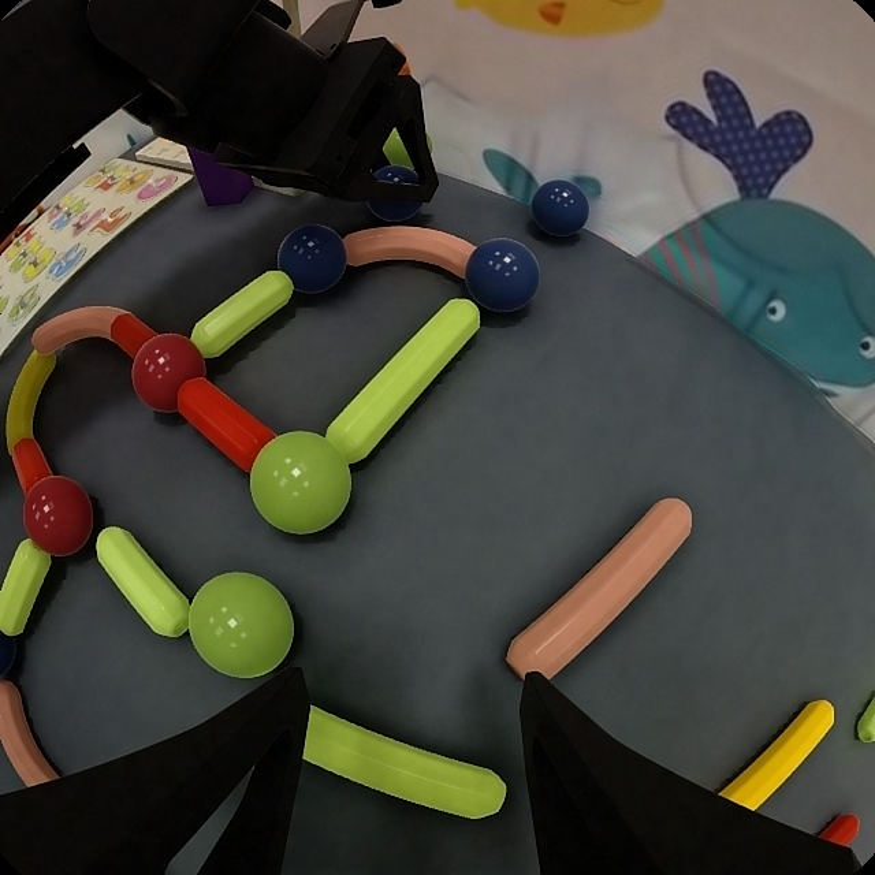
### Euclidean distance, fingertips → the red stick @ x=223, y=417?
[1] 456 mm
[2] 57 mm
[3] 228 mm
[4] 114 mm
4

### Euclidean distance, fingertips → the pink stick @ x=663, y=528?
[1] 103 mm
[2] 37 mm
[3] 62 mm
1

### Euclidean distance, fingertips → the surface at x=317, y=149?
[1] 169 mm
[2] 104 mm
1

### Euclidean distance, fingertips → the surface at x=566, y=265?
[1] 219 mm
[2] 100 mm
1

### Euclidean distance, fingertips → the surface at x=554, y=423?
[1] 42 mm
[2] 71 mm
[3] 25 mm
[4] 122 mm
4

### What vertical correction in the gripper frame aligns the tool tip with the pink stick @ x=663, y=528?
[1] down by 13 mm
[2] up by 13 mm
2

